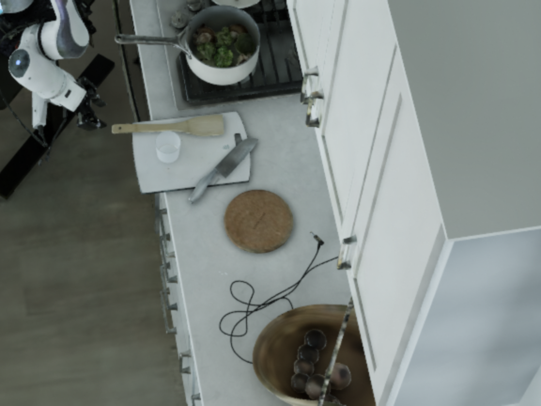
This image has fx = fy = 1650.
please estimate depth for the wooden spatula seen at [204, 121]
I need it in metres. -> 4.44 meters
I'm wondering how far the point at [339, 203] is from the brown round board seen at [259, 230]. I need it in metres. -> 0.63 meters
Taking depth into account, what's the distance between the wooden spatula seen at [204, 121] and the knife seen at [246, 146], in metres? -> 0.13 meters
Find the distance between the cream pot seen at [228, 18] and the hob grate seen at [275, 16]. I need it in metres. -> 0.15 meters
